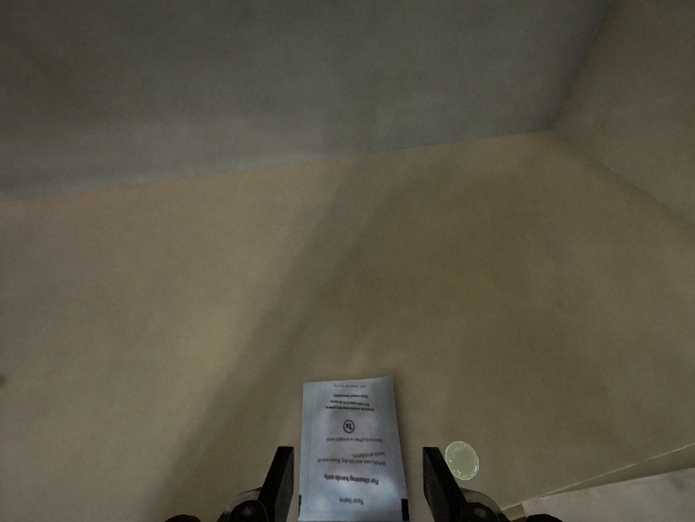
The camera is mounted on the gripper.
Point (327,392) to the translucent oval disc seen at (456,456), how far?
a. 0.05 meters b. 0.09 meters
b.

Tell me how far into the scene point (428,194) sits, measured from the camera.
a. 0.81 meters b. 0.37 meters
b.

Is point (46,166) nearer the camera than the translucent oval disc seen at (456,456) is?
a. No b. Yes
a.

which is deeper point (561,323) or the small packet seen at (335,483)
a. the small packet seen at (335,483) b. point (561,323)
b.

